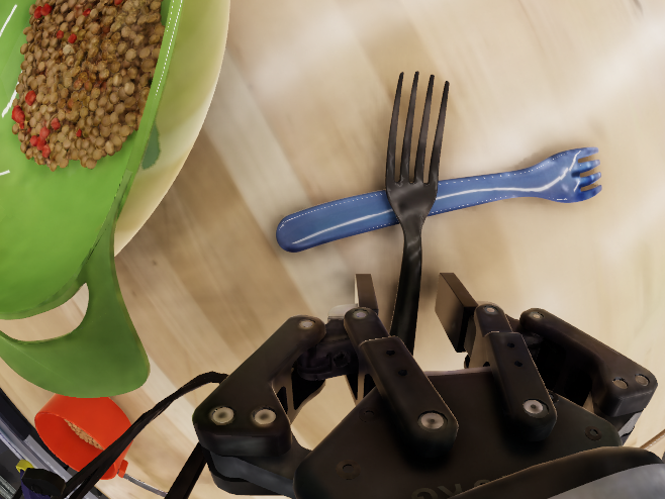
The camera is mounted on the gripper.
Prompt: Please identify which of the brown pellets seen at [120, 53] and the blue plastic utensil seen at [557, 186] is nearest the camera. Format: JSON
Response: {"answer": "brown pellets"}

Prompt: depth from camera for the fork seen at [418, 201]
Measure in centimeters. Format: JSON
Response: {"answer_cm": 15}

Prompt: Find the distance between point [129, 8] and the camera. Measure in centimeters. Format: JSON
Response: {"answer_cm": 12}

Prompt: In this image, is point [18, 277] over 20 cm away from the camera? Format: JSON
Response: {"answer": false}

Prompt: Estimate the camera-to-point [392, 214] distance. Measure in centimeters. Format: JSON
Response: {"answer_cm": 16}

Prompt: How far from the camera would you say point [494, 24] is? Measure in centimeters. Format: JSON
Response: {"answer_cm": 13}

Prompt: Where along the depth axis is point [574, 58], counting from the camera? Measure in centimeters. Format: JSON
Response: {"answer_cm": 14}

